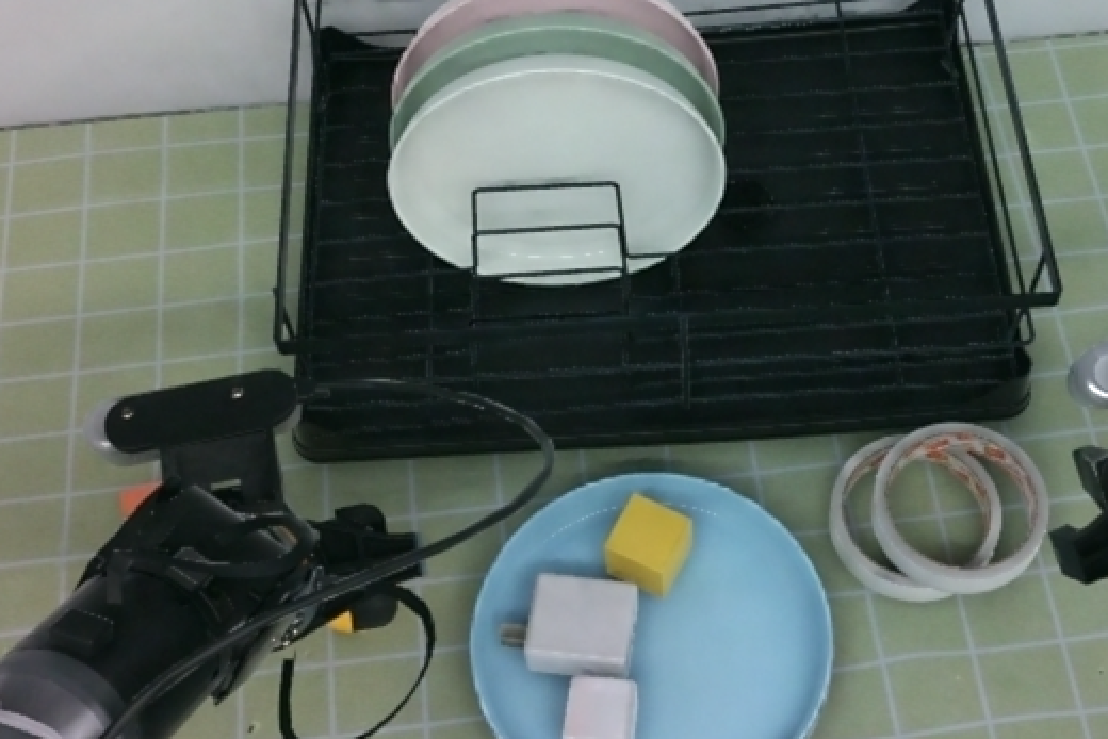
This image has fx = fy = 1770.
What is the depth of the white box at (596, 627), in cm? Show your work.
Physical size ≈ 5.4 cm
Opposite edges: (528, 620), (634, 632)
Size in the image = sqrt((634 - 528)^2 + (632 - 620)^2) = 107 px
Distance = focal length * physical size / size in the image = 1770 * 5.4 / 107 = 89.3 cm
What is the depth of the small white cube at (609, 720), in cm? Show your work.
Physical size ≈ 3.3 cm
Opposite edges: (567, 715), (634, 723)
Size in the image = sqrt((634 - 567)^2 + (723 - 715)^2) = 67 px
Distance = focal length * physical size / size in the image = 1770 * 3.3 / 67 = 87.2 cm
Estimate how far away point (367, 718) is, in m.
0.905
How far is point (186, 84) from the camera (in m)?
1.152
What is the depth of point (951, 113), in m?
1.102
